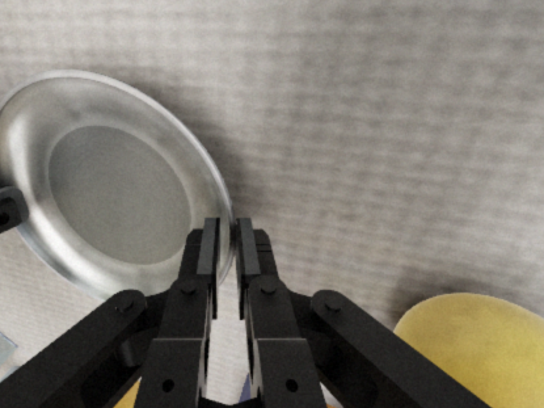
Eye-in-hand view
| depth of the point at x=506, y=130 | 0.12 m. |
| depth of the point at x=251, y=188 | 0.15 m. |
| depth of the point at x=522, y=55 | 0.11 m. |
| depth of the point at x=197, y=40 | 0.11 m. |
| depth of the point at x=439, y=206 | 0.14 m. |
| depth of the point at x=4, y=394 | 0.06 m. |
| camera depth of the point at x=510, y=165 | 0.13 m. |
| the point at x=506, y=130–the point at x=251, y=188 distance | 0.10 m. |
